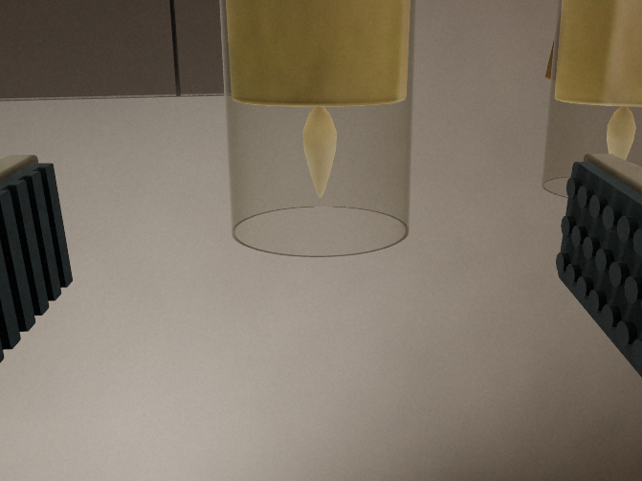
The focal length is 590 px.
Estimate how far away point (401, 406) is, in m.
1.86
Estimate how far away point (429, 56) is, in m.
1.60
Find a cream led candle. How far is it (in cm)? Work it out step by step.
Pixel: (289, 85)
Edges: (221, 51), (415, 51)
Size in pixels = 415 - 221 = 194 px
True size ≈ 4.8 cm
Distance = focal length × true size / size in pixels = 590 × 4.8 / 194 = 14.6 cm
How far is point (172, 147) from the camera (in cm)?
142.0
